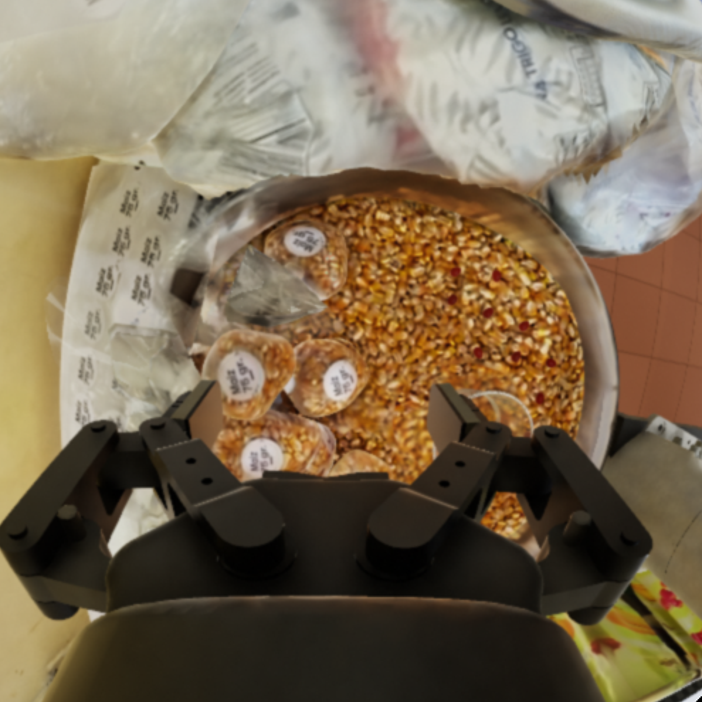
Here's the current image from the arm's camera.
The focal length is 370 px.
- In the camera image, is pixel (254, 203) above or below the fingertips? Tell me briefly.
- In the camera image, pixel (254, 203) is above the fingertips.
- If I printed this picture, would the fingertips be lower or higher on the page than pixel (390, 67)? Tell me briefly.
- The fingertips are lower in the picture.
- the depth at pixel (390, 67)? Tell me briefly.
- It's about 152 millimetres away.
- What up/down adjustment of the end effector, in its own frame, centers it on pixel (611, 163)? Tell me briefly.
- It's 128 millimetres up.
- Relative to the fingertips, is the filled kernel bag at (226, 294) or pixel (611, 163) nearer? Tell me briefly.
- closer: the filled kernel bag at (226, 294)
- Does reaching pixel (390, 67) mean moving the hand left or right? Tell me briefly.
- From what I can see, right.
